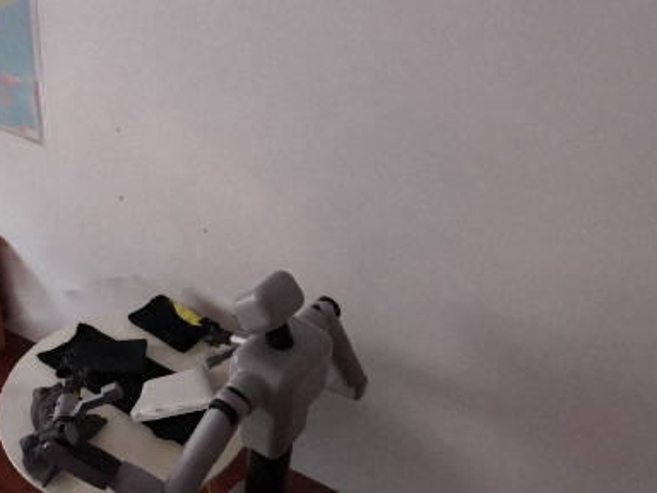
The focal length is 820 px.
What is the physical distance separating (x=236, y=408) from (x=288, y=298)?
0.982ft

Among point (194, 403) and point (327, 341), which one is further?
point (194, 403)

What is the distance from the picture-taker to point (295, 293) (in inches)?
81.95

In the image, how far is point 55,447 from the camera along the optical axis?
199.4 cm

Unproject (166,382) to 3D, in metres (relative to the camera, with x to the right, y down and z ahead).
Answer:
(-0.523, 0.440, 2.637)

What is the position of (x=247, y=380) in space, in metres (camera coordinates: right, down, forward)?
(-0.207, 0.342, 2.082)

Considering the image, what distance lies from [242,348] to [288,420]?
22.7 centimetres

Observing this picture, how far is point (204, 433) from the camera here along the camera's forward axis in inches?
80.05

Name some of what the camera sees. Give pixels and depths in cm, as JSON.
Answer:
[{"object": "folded black shirt", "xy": [170, 326], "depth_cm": 282.6}]

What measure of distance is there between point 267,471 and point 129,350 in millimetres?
660

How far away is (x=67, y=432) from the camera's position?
2.014m

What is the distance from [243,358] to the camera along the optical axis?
2.124 metres

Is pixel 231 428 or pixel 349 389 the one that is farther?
pixel 349 389

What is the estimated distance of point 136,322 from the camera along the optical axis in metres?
2.849

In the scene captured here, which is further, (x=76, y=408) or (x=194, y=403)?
(x=194, y=403)

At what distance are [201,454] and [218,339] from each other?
753mm

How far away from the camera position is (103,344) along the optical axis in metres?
2.729

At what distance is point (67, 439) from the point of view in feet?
6.582
